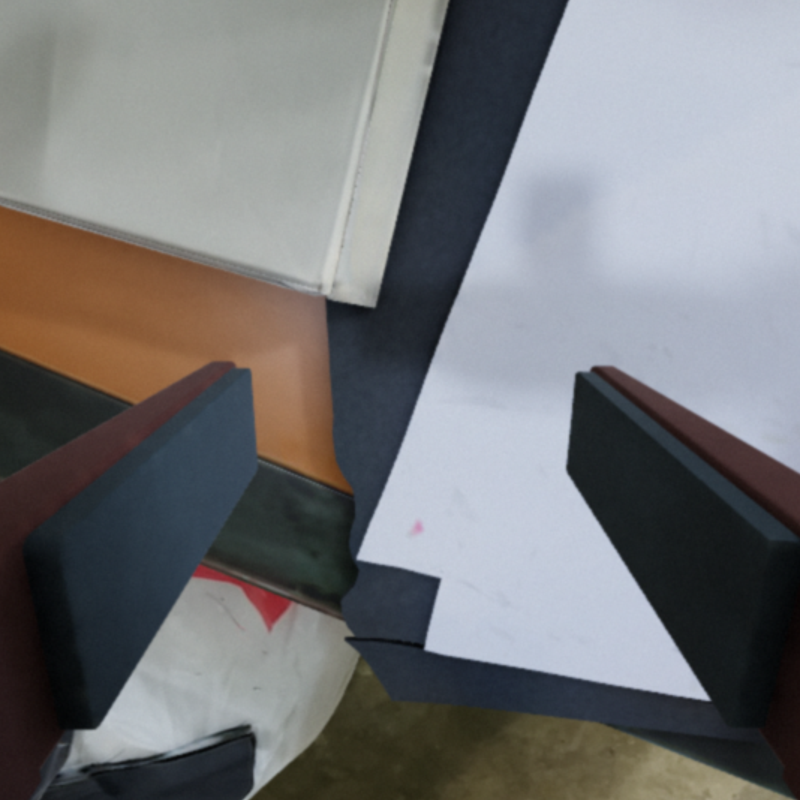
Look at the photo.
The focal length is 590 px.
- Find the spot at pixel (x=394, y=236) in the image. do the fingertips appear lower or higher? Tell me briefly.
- In the image, the fingertips appear lower than the spot at pixel (x=394, y=236).
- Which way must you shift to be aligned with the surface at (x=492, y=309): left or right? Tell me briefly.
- Should be right.
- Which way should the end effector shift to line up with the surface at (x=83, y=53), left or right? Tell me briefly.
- Left.
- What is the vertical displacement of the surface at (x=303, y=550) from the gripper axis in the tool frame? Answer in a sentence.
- Move 0.121m down.
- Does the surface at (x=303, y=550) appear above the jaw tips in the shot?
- No.
